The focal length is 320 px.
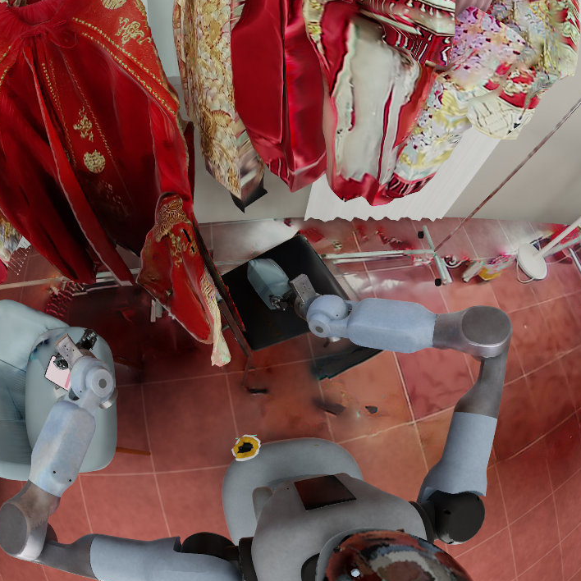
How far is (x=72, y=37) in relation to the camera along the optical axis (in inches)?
14.09

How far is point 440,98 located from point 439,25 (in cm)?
18.8

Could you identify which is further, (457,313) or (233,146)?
(233,146)

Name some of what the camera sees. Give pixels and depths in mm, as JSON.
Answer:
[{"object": "red satin skirt", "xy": [284, 105], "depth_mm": 544}, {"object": "gold patterned garment", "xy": [234, 154], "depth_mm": 642}, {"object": "red gold embroidered jacket", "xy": [164, 249], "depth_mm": 679}, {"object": "red garment", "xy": [75, 157], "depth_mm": 586}]

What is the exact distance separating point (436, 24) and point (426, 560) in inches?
25.53

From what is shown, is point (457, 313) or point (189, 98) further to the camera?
point (189, 98)

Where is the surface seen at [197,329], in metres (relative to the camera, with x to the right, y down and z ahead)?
(-0.245, 0.101, 0.805)

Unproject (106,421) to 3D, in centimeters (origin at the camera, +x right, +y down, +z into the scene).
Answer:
(-60.3, 41.4, 84.8)

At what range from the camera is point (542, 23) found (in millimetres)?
291

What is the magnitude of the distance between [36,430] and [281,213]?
5.241 feet

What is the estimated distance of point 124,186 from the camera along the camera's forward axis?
0.707 meters

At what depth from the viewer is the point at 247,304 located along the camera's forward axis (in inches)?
42.75

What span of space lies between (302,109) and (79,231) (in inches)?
27.08

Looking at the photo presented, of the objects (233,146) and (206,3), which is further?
(233,146)

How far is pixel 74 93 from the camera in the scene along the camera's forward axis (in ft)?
1.528

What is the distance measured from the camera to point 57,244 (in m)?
0.722

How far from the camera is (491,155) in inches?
56.56

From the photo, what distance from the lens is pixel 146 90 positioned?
18.25 inches
